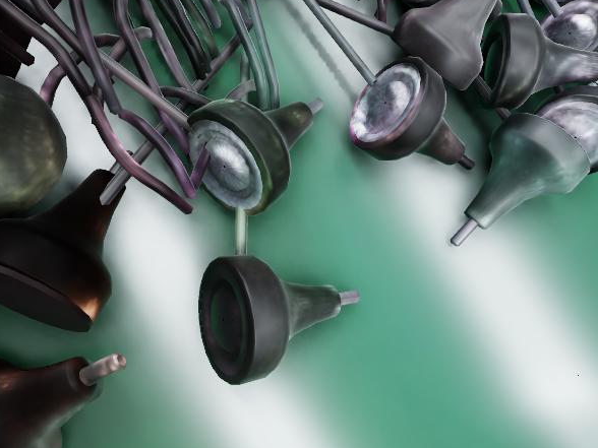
[request] Which is nearer to us in this shot, the dark flared cone located at <258, 143> or the point at <295, 262>?
[reply] dark flared cone located at <258, 143>
[request] Which has more distance from the camera: the point at <182, 16> or the point at <590, 222>?
[reply] point at <590, 222>
[request] i need the depth for the point at <447, 29>
I need it in cm. Digits only.
[reply] 10.5
[request] Report the depth value at the point at <268, 10>. I need it in cm. Digits only.
[reply] 11.9
[request] distance the dark flared cone located at <258, 143> and the point at <320, 107>
I need it in cm. Digits only.
[reply] 3.7
[request] Compute the depth of the point at <320, 107> in camera coordinates. I need it in cm. Digits only.
[reply] 11.5
[request] i need the depth for the point at <229, 185>
I need it in cm. Digits only.
[reply] 9.7
